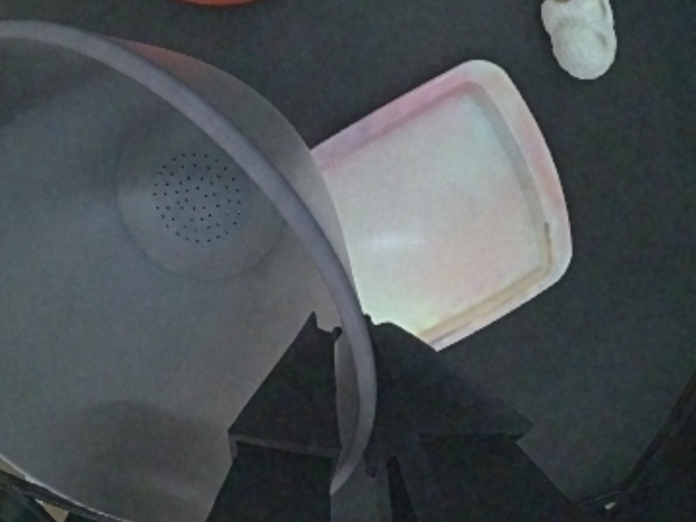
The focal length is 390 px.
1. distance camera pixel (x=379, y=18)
roughly 0.168 m
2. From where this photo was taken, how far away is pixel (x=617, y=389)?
roughly 0.305 m
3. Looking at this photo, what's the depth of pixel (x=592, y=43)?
roughly 0.143 m
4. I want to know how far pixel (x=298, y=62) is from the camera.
roughly 0.176 m
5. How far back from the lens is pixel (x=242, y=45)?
roughly 0.170 m
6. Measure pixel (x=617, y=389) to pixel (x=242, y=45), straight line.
roughly 0.417 m
